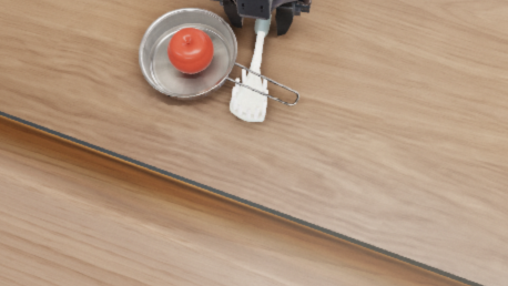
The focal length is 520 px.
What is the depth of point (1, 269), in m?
0.36
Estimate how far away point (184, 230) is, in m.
0.37
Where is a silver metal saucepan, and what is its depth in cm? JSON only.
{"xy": [171, 82], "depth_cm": 52.4}
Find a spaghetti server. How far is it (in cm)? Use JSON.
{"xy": [241, 104], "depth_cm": 48.5}
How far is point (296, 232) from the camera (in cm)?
36.2
